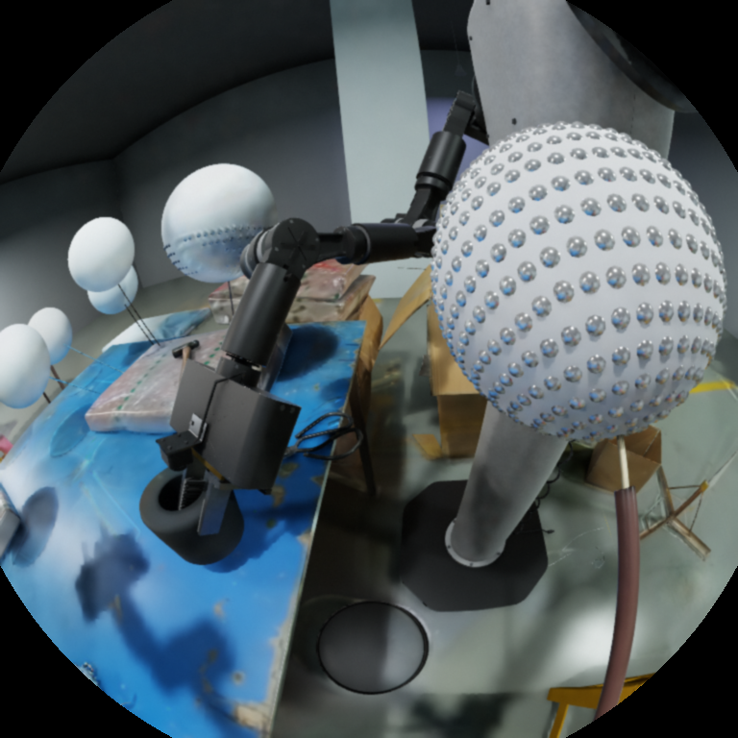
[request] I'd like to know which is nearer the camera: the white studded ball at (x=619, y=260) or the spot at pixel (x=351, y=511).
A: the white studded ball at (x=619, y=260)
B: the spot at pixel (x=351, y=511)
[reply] A
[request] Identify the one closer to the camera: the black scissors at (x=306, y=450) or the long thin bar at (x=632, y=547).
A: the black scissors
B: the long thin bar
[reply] B
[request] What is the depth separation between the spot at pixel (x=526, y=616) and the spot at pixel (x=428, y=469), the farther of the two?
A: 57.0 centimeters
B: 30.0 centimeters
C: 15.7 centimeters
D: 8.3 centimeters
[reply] A
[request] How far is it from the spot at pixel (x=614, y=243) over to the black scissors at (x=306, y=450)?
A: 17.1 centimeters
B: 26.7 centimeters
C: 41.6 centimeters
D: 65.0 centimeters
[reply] C
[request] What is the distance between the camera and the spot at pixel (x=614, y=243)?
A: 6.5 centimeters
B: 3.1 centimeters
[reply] A
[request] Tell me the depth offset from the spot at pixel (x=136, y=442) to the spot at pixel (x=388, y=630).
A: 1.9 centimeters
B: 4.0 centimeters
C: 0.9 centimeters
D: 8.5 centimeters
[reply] D
